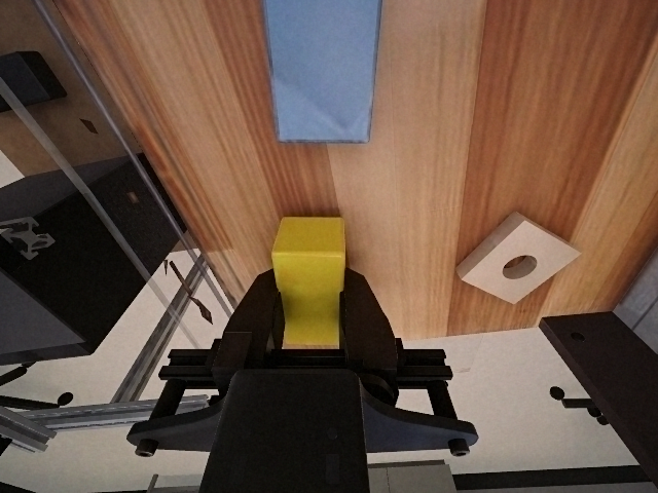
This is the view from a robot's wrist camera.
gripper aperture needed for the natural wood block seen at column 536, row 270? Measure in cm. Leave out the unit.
4
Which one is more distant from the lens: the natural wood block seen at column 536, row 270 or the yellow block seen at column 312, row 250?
natural wood block
